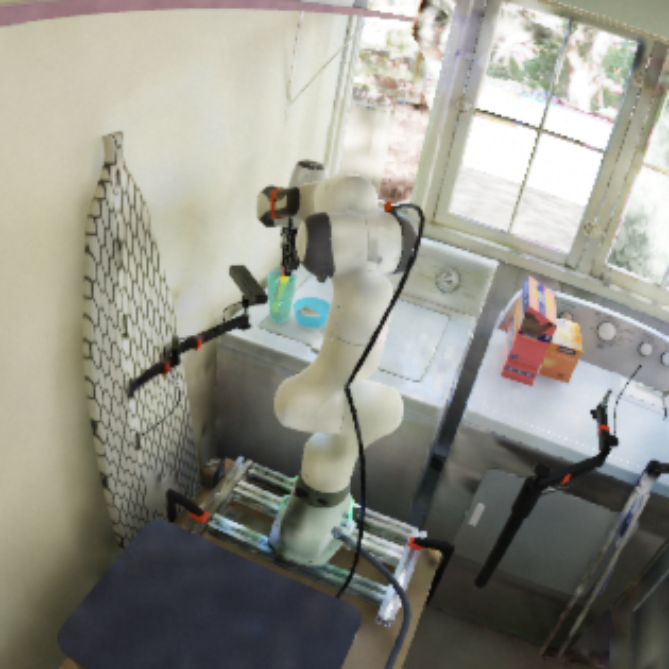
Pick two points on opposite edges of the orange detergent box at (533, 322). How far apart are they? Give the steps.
Real span ≈ 29.9 cm
Endpoints: (515, 380), (545, 288)
Span in pixels = √((545 - 515)² + (380 - 288)²) = 97 px
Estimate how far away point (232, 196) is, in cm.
152.9
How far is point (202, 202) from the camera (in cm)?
139.3
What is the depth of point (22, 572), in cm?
111.7
